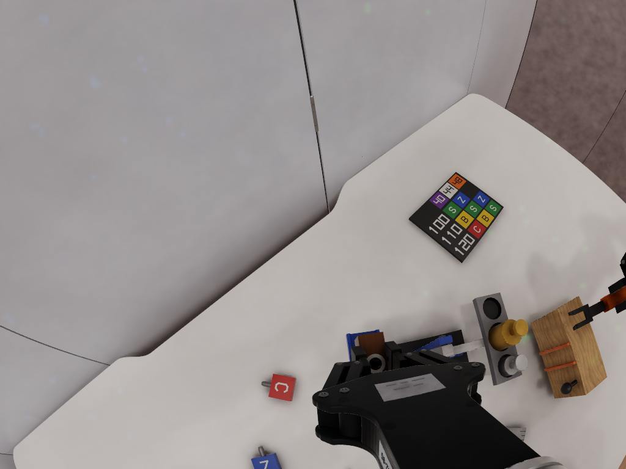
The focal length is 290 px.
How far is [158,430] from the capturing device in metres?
0.258

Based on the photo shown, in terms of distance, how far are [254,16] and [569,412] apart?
1.699ft

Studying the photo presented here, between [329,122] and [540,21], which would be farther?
[540,21]

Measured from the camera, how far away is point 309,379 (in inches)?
11.07

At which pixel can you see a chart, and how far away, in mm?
(453, 205), 364 mm

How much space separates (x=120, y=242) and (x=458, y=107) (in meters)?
0.586

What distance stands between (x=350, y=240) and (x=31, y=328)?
1.291ft

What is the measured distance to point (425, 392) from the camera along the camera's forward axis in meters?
0.109

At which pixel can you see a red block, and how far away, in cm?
[280,385], 27.2 cm

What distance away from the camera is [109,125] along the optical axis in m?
0.159

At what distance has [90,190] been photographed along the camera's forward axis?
0.178m

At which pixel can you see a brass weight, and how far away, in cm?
[510,330], 20.2 cm

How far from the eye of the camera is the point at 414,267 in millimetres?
332

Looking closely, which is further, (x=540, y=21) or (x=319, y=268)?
(x=540, y=21)

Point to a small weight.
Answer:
(519, 362)

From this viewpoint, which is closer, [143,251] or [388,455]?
[388,455]

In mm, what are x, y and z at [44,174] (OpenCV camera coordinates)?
(-191, -43, 141)

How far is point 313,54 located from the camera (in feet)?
0.765

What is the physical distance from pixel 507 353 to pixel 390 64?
0.341 meters

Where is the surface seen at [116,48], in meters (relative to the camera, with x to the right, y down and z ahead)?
(-0.125, -0.118, 0.128)

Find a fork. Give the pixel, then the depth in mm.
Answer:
(611, 301), 154 mm

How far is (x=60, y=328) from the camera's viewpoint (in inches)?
8.71
